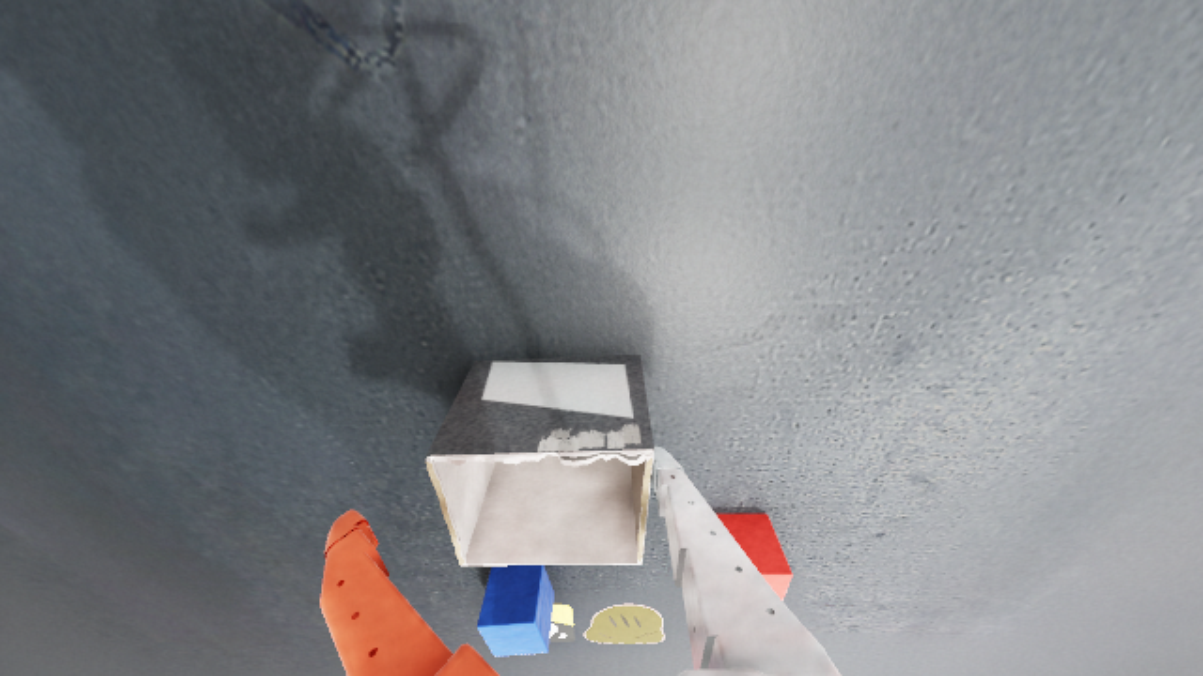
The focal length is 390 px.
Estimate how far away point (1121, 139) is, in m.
0.11
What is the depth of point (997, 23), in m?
0.10
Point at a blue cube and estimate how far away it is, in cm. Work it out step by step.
Pixel: (531, 590)
Edge pixels: (481, 611), (552, 611)
Span in pixels = 552 − 481 = 71 px
Actual span ≈ 3.7 cm
Distance from the camera = focal length × actual span / span in pixels = 390 × 3.7 / 71 = 20.3 cm
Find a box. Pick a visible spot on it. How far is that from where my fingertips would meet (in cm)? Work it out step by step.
Where the fingertips would meet: pixel (606, 455), depth ≈ 13.2 cm
Box: pixel (506, 489), depth ≈ 15.2 cm
Forward = object depth − fingertip depth = 15.2 − 13.2 = 2.0 cm
Right of the fingertips ≈ -3.9 cm
Down from the fingertips ≈ 2.0 cm
Distance = √(forward² + right² + down²) = √(2.0² + (-3.9)² + 2.0²) = 4.8 cm
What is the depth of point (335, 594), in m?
0.09
